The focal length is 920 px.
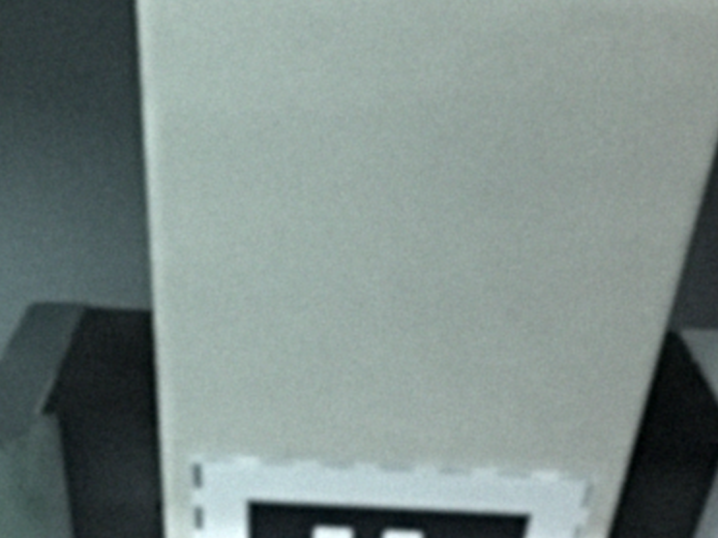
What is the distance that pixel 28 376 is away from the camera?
0.068 metres

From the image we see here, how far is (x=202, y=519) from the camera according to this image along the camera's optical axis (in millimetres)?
64

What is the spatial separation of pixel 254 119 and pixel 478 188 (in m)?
0.013

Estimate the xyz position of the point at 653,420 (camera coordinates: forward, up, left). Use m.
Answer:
(0.069, -0.011, -0.021)

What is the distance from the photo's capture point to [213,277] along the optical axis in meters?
0.055

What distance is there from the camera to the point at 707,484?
0.227 ft

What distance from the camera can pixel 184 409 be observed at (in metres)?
0.059

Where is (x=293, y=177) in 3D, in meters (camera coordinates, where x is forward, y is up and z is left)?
(0.051, 0.005, 0.004)

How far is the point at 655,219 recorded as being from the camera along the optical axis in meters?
0.053

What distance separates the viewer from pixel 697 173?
0.052 metres

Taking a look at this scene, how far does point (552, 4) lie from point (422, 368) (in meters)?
0.023

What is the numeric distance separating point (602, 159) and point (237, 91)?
2.0 cm

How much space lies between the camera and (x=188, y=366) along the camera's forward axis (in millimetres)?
58

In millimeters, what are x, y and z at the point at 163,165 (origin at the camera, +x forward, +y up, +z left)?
(51, 6, 11)

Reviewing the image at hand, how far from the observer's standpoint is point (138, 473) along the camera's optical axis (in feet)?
0.222
